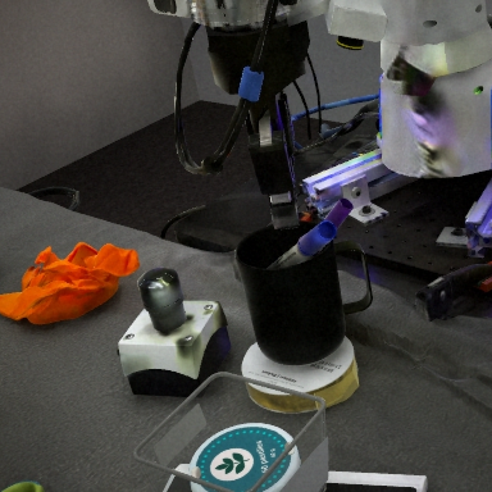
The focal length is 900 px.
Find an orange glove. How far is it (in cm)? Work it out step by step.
Pixel: (99, 277)
Opposite edges: (38, 253), (93, 308)
Apparent size = √((93 - 38)² + (308 - 253)²) = 78 px
Physical size ≈ 8.2 cm
Depth = focal length × physical size / apparent size = 900 × 8.2 / 78 = 94.6 cm
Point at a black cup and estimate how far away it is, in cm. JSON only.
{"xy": [294, 328], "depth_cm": 74.6}
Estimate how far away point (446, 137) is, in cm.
92.4
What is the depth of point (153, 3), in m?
0.726
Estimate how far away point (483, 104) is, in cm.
91.0
